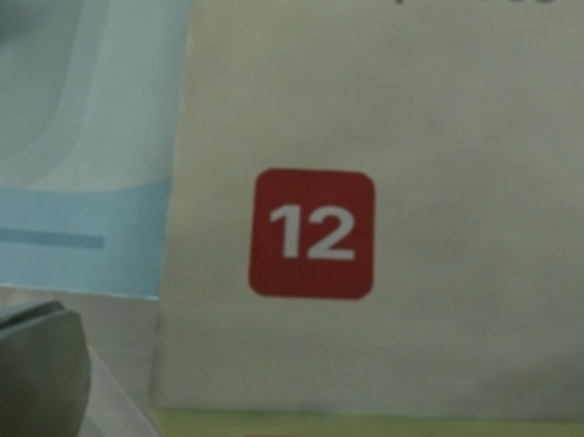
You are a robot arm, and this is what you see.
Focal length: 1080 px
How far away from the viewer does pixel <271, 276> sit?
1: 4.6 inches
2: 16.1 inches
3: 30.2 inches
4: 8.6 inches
1
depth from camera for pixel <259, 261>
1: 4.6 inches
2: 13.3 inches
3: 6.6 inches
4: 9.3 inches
1
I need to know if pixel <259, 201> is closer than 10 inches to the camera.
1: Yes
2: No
1
